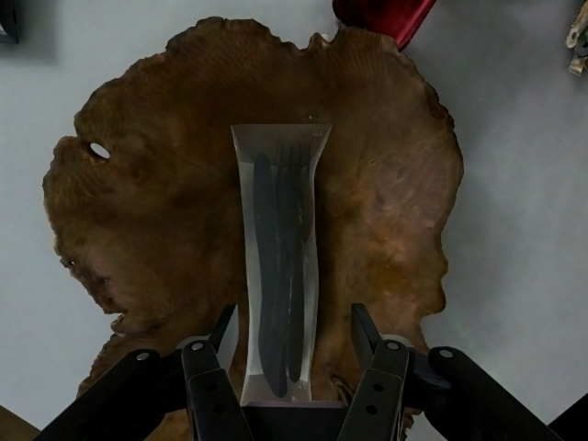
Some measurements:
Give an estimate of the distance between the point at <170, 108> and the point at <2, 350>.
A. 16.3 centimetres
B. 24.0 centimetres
B
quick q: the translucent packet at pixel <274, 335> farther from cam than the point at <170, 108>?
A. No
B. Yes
B
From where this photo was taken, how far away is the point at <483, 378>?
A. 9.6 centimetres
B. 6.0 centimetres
A
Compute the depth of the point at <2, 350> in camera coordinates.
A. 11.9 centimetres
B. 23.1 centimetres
B
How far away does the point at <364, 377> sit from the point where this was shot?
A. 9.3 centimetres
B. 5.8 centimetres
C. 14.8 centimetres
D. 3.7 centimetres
A
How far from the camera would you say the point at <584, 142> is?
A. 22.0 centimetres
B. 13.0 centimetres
A
